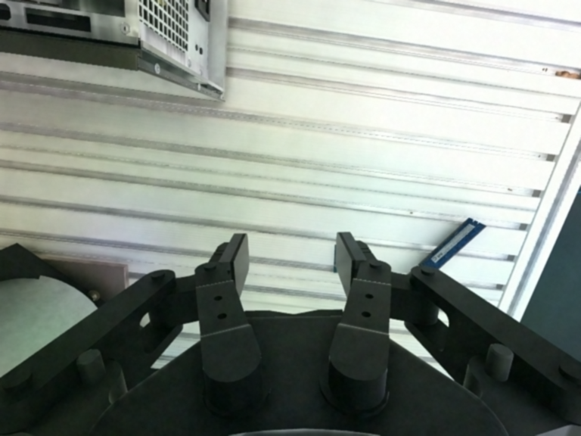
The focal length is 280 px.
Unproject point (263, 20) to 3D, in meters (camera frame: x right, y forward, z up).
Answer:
(-0.025, 0.264, 0.184)

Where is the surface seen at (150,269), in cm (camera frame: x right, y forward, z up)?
(-16.8, 34.3, -6.2)

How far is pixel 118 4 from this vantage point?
0.117m

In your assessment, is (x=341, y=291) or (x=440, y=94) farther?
(x=341, y=291)

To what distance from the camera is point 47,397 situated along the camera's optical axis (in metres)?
0.064

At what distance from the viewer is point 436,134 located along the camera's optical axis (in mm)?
297

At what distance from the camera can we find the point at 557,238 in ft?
3.937

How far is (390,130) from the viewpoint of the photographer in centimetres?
29.5

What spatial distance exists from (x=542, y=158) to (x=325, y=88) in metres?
0.255

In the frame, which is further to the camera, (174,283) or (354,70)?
(354,70)

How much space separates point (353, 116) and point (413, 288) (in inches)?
8.90

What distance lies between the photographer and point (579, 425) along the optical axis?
60mm

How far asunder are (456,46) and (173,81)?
266mm

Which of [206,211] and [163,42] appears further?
[206,211]

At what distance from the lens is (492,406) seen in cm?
6.5

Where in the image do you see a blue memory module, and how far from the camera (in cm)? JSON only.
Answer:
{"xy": [440, 255], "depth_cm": 31.9}

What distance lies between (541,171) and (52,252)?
560 millimetres

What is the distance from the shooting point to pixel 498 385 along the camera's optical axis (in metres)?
0.070
